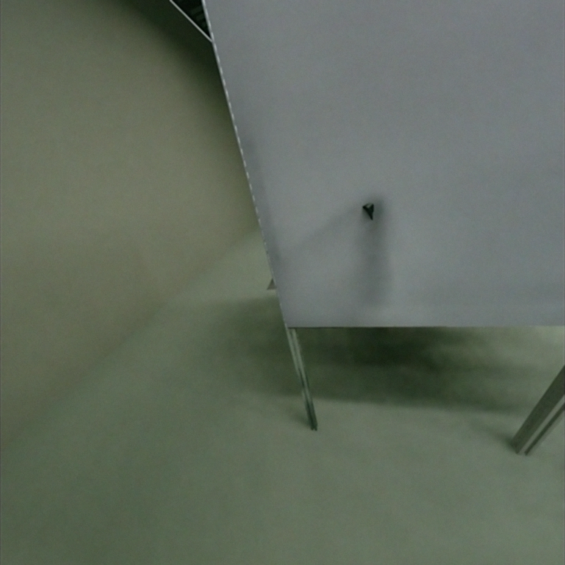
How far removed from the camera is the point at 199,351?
1587mm

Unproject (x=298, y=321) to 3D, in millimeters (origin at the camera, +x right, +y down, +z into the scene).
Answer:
(49, 119, 625)

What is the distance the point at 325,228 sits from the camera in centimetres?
46.5

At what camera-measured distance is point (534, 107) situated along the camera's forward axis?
31.0 centimetres

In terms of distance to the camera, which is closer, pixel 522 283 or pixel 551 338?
pixel 522 283

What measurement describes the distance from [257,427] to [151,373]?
951 millimetres

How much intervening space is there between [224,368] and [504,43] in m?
1.604

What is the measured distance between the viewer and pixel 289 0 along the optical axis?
0.304m

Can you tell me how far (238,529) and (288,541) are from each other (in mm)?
187

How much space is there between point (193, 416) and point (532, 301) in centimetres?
145.0

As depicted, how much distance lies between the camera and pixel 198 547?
0.720 meters

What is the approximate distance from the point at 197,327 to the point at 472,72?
79.92 inches

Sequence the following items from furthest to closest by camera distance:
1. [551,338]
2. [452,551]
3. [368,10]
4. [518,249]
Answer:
[551,338]
[452,551]
[518,249]
[368,10]

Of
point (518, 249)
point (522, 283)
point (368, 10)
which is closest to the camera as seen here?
point (368, 10)

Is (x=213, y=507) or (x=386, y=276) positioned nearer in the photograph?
(x=386, y=276)

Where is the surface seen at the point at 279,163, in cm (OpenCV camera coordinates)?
(-0.7, -24.4, 41.7)

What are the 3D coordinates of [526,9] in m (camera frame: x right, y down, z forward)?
(0.321, -0.360, 0.268)

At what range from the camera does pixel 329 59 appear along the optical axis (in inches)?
12.87

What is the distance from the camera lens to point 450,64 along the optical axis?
11.99 inches

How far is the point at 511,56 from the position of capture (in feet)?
0.950

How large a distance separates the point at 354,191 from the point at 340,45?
0.710 feet

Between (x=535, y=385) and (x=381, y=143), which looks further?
(x=535, y=385)

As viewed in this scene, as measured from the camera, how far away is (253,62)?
347mm
